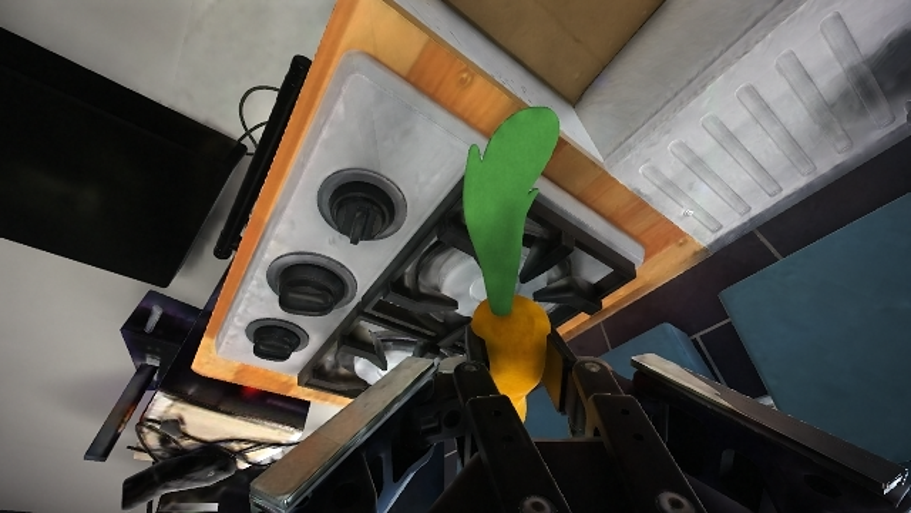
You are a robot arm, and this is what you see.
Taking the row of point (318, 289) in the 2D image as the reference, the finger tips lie below it.
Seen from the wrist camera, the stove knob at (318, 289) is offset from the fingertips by 11 centimeters to the left.
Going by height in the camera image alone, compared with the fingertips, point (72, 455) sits lower.
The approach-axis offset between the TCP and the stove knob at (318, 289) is 7 centimeters.
